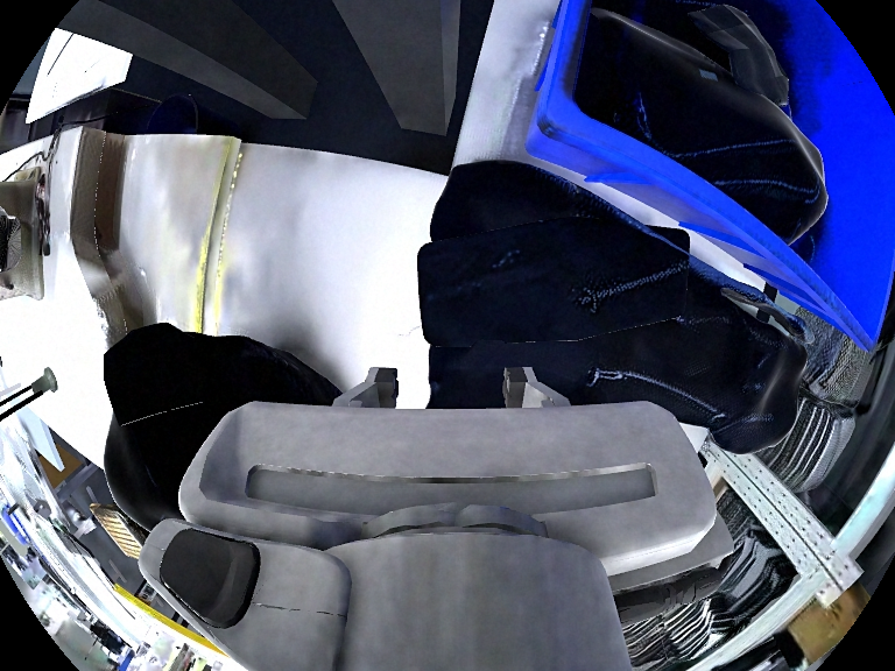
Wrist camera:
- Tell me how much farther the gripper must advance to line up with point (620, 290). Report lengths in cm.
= 16.4
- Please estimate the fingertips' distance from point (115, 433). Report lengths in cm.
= 43.5
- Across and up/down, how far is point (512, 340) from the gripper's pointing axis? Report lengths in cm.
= right 6.6, down 6.0
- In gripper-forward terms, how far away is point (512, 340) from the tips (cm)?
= 15.9
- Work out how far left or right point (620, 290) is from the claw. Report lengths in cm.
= right 18.6
